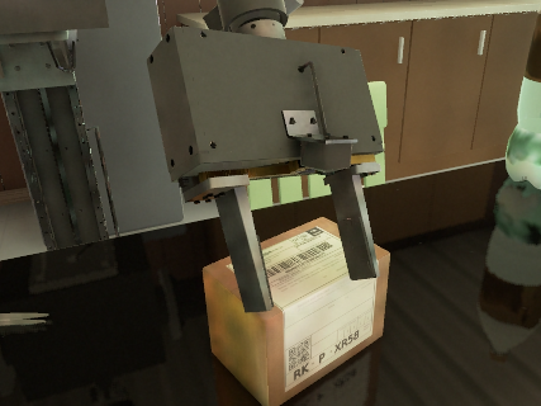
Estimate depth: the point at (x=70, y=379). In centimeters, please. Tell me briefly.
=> It's 39.9 centimetres away.
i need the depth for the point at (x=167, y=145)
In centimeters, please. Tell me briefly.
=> The point at (x=167, y=145) sits about 29.3 centimetres away.
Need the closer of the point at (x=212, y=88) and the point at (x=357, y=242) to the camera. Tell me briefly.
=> The nearer one is the point at (x=212, y=88).
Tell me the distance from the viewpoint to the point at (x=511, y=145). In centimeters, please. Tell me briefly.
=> Roughly 70.3 centimetres.
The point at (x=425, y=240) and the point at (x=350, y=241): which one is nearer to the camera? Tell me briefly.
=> That would be the point at (x=350, y=241).
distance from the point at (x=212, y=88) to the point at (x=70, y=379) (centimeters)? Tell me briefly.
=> About 28.2 centimetres.
